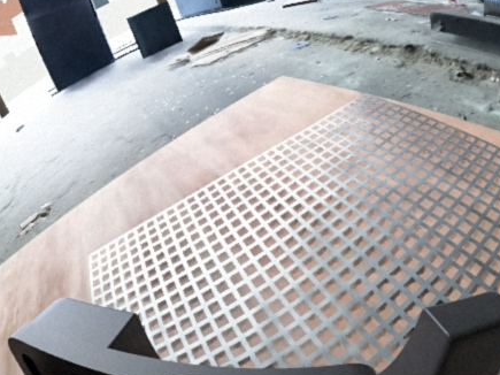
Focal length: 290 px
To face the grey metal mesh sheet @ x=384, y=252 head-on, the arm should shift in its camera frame up.
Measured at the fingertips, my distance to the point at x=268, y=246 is 12.1 centimeters.
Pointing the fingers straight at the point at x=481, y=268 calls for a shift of 14.8 centimeters to the right and 2.5 centimeters up.
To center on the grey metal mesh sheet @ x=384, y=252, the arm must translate right.
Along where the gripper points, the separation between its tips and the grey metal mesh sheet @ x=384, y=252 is 8.2 centimeters.
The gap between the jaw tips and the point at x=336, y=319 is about 6.3 centimeters.
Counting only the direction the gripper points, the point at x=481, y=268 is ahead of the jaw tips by 4.2 centimeters.
